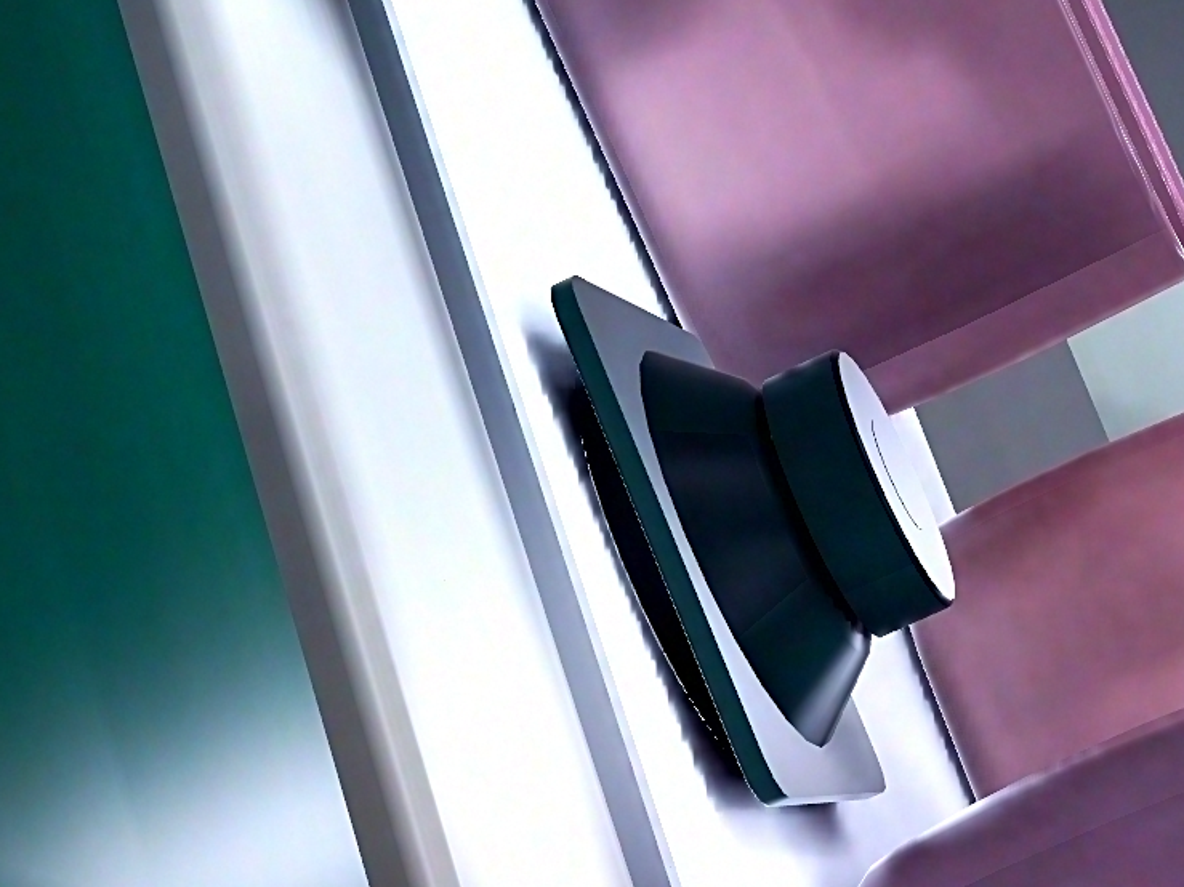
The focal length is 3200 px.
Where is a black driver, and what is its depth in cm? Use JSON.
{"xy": [779, 581], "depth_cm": 30.1}
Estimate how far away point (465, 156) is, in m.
0.31
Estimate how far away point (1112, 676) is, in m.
0.42
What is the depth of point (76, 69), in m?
0.23
